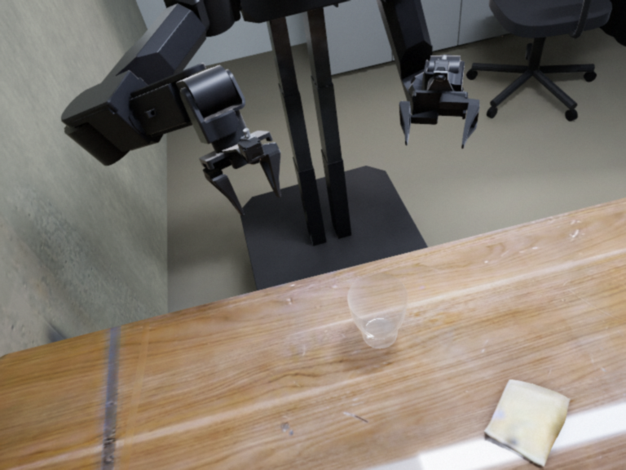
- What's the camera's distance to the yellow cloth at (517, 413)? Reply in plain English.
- The camera sees the yellow cloth at (517, 413) at a depth of 69.5 centimetres.
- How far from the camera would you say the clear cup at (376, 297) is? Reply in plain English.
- In this image, the depth of the clear cup at (376, 297) is roughly 81.2 centimetres.
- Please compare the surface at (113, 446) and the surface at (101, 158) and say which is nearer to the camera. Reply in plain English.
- The surface at (113, 446) and the surface at (101, 158) differ in depth, and the closer of them is the surface at (113, 446).
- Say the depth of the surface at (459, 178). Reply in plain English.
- The surface at (459, 178) sits 228.2 centimetres from the camera.
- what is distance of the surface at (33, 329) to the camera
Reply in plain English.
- In this image, the depth of the surface at (33, 329) is roughly 104.7 centimetres.
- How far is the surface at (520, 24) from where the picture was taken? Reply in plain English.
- The surface at (520, 24) is at a depth of 217.7 centimetres.
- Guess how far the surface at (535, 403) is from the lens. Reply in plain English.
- From where the picture was taken, the surface at (535, 403) is about 70.0 centimetres away.
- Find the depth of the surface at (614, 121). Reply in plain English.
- The camera depth at the surface at (614, 121) is 239.9 centimetres.
